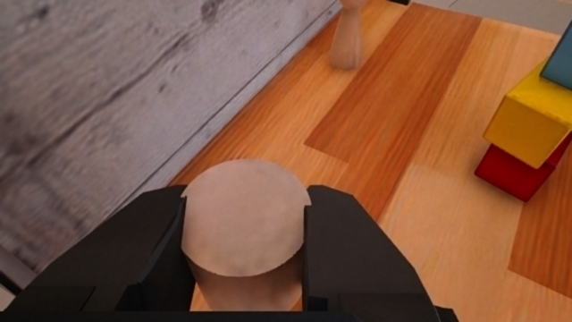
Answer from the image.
**Question:** Estimate the true distance between the yellow block at (541, 111) and the wooden pin at (347, 60).
**Answer:** 13.6 centimeters

**Question:** The wooden pin at (347, 60) and the yellow block at (541, 111): which of them is farther from the lens?
**Answer:** That would be the wooden pin.

**Question:** Guess how far the spot at pixel (220, 272) is from the lens.
**Answer:** 7.1 centimeters.

**Question:** From the camera's point of view, which is nearer: the spot at pixel (398, 257) or the spot at pixel (561, 120)?
**Answer:** Should be the spot at pixel (398, 257).

**Question:** What is the true 3D distance from the spot at pixel (332, 57) to the spot at pixel (540, 177)?
**Answer:** It comes to 15.1 centimeters.

**Question:** In this picture, how far from the camera is the spot at pixel (332, 57)?
**Answer:** Around 27.3 centimeters.

**Question:** Could you check which is nearer to the camera, the spot at pixel (540, 177) or the spot at pixel (528, 45)?
**Answer:** Going with the spot at pixel (540, 177).

**Question:** Find the distance between the spot at pixel (220, 272) and the spot at pixel (528, 45).
**Answer:** I'd say 31.7 centimeters.

